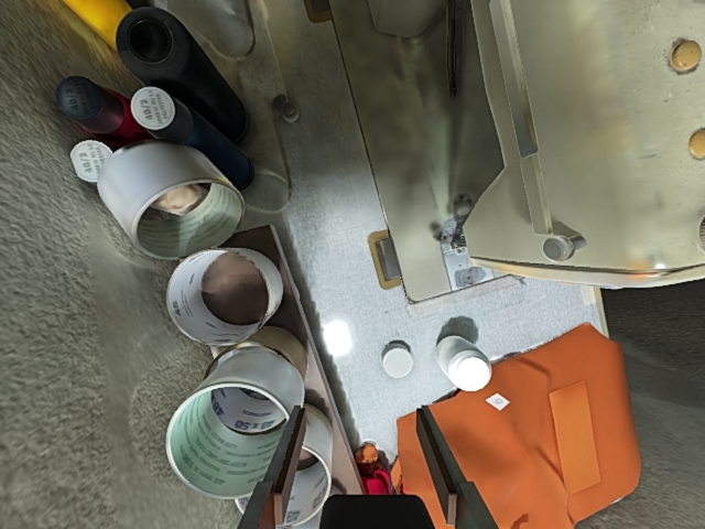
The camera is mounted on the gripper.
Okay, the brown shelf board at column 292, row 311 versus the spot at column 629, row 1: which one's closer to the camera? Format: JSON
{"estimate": "spot at column 629, row 1"}
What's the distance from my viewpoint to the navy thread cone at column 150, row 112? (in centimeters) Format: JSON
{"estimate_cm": 16.0}
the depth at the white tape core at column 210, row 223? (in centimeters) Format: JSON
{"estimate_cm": 22.9}
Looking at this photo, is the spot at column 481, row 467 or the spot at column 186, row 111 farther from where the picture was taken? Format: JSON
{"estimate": "spot at column 481, row 467"}
